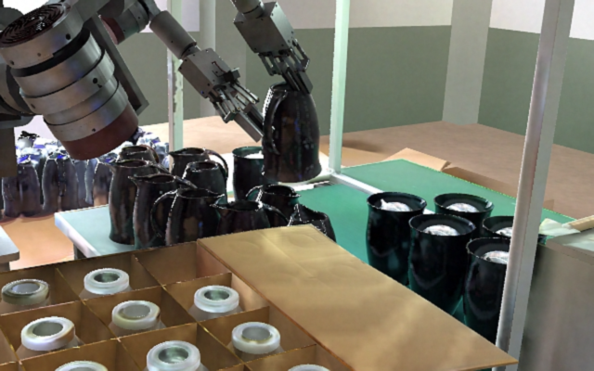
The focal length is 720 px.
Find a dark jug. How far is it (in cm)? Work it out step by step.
Position in the image: (59, 168)
Opposite edges: (41, 182), (77, 180)
Span in the image = √((77 − 41)² + (182 − 180)²) = 36 px
Physical span ≈ 12.1 cm
Distance from the camera = focal length × physical span ÷ span in the image = 720 × 12.1 ÷ 36 = 242.0 cm
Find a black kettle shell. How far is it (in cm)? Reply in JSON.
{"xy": [301, 142], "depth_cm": 145.8}
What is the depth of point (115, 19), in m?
1.394
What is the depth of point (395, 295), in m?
1.014
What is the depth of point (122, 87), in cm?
88.3
